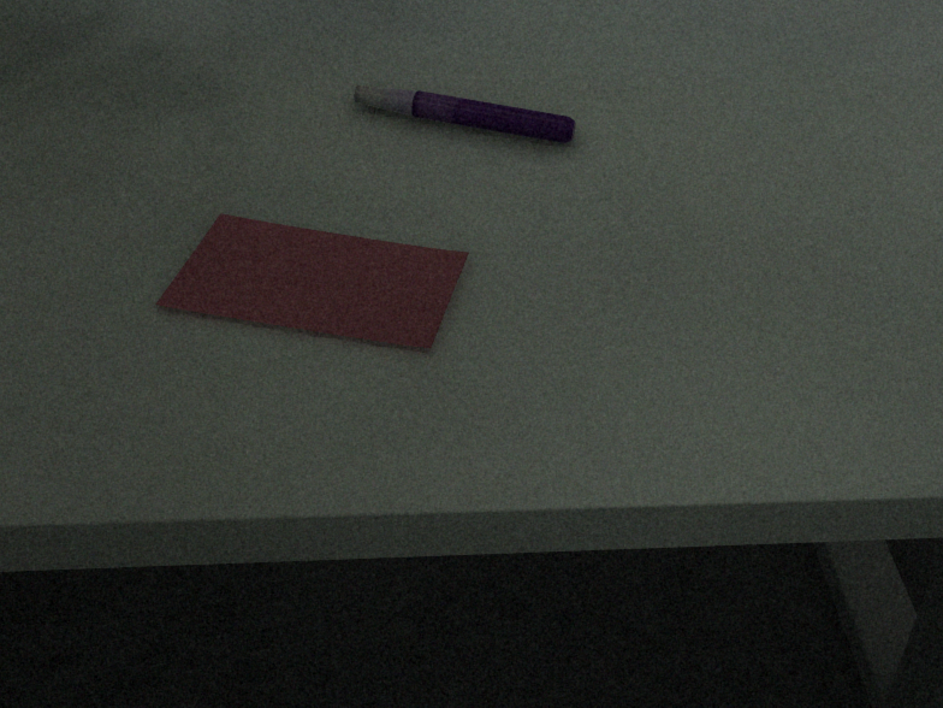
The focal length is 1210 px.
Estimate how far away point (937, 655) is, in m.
1.169
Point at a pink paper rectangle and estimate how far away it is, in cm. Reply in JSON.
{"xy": [380, 308], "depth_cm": 53.8}
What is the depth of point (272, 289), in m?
0.543
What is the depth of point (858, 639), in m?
1.355
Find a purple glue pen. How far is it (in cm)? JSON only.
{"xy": [479, 118], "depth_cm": 67.8}
